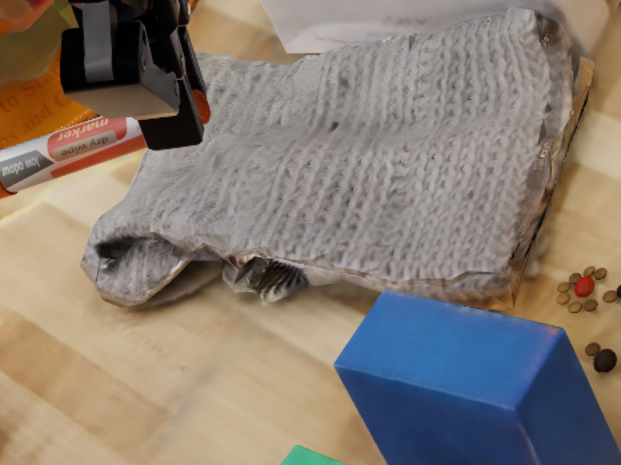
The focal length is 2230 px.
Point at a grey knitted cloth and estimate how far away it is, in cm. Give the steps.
Pixel: (471, 103)
Edges: (142, 155), (567, 158)
Apparent size = √((567 − 142)² + (158 − 155)²) = 425 px
True size ≈ 18.8 cm
Depth = focal length × true size ÷ apparent size = 2230 × 18.8 ÷ 425 = 98.6 cm
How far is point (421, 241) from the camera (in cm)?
87.3
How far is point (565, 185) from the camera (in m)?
0.896
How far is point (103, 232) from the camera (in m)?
0.941
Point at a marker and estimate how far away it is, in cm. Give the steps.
Pixel: (84, 141)
Edges: (61, 129), (75, 171)
Apparent size = √((75 − 61)² + (171 − 129)²) = 44 px
True size ≈ 1.7 cm
Depth = focal length × true size ÷ apparent size = 2230 × 1.7 ÷ 44 = 86.2 cm
